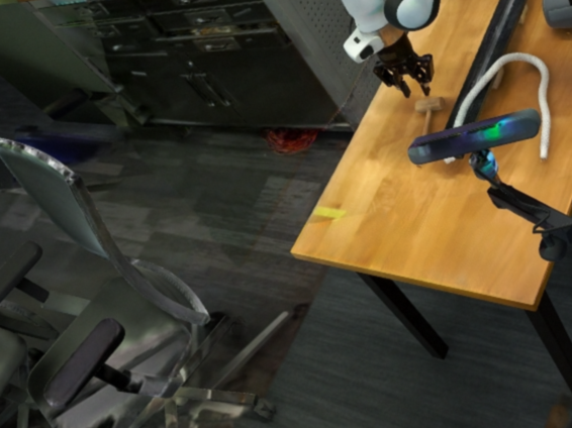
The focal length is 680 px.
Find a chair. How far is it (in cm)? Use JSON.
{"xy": [122, 333], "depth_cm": 170.9}
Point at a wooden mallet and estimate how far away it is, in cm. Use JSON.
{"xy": [429, 109], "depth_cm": 159.8}
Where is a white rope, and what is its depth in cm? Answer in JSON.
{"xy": [542, 87], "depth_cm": 148.0}
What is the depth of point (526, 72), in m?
1.553
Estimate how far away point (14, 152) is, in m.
1.790
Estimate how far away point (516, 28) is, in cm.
164.5
